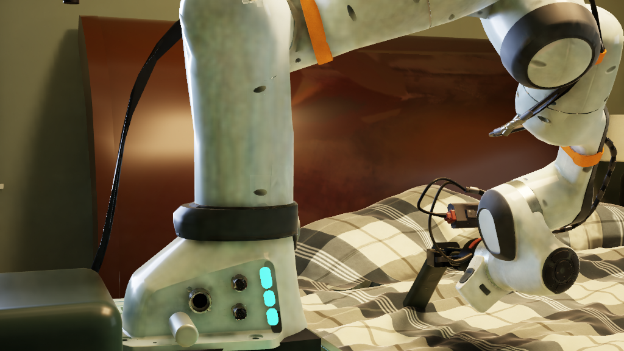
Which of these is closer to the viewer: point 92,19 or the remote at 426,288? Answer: the remote at 426,288
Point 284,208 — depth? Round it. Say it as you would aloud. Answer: three feet
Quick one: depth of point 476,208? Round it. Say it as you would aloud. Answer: four feet
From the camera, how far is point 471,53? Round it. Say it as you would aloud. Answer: nine feet
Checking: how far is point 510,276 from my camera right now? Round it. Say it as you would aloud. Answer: four feet
